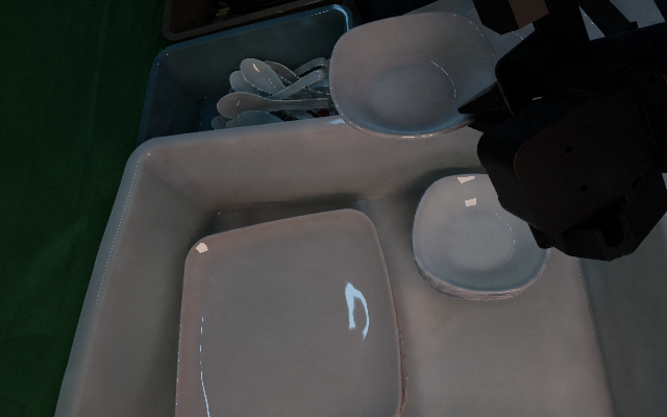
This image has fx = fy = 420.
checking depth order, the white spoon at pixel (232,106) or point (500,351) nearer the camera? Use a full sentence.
Of the two, the white spoon at pixel (232,106) and point (500,351), the one nearest the camera is point (500,351).
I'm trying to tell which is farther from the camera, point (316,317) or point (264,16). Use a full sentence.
Checking point (316,317) against point (264,16), the farther from the camera turns out to be point (264,16).
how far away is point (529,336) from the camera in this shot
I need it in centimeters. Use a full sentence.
Point (529,336) has a depth from the camera of 42.7 cm.
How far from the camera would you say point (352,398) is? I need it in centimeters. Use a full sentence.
From where the picture was taken, point (352,398) is about 40.3 cm away.
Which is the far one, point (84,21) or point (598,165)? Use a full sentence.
In terms of distance to the camera, between point (84,21) and point (598,165) the larger belongs to point (84,21).
